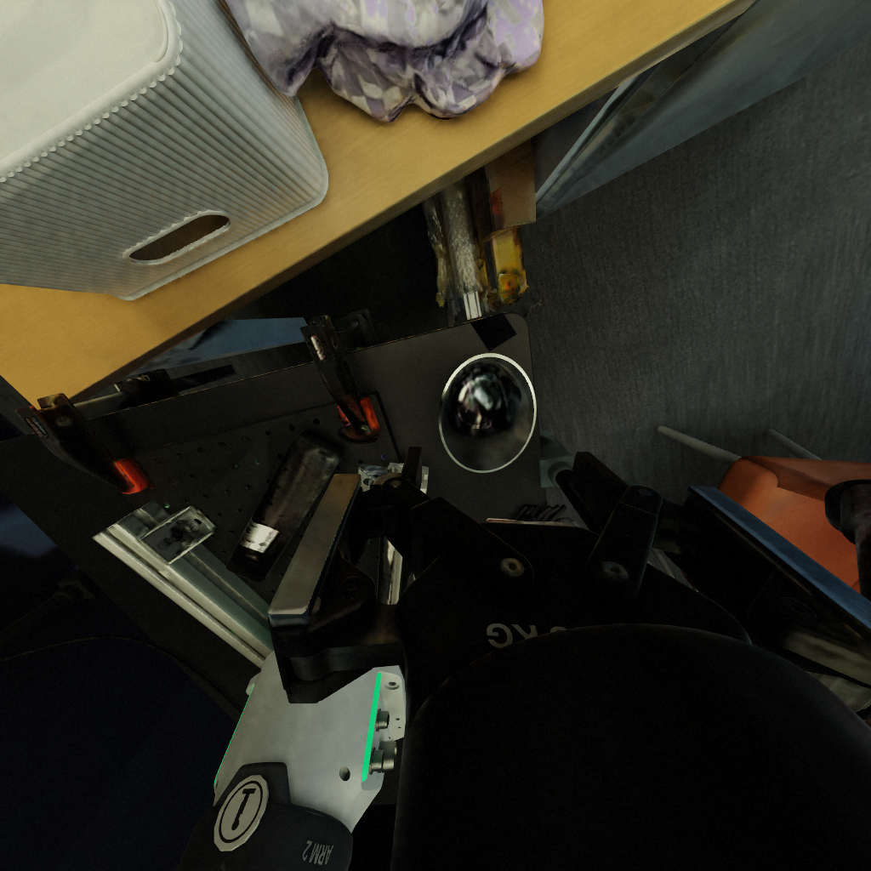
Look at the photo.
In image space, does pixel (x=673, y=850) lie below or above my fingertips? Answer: below
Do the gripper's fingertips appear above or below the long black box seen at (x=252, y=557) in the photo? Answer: above
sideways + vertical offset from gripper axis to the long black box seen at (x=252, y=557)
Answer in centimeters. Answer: 23.4 cm to the left and 15.7 cm down
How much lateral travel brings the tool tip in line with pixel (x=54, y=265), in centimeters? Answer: 35.6 cm to the left
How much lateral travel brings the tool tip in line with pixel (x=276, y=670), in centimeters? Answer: 20.1 cm to the left
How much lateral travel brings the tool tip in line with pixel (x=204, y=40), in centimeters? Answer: 15.9 cm to the left
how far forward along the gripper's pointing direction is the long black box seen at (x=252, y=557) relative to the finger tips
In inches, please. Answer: 2.4 in
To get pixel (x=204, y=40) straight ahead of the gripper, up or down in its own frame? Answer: up
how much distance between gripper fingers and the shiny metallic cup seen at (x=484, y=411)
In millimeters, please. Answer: 100 mm
